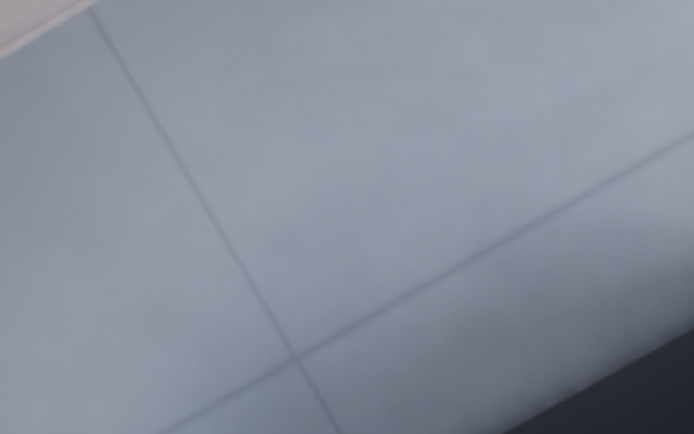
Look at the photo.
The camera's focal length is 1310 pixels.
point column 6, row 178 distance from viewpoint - 1029 mm.
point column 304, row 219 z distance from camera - 1059 mm.
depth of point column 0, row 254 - 1039 mm.
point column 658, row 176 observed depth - 1081 mm.
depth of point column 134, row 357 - 1064 mm.
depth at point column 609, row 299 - 1094 mm.
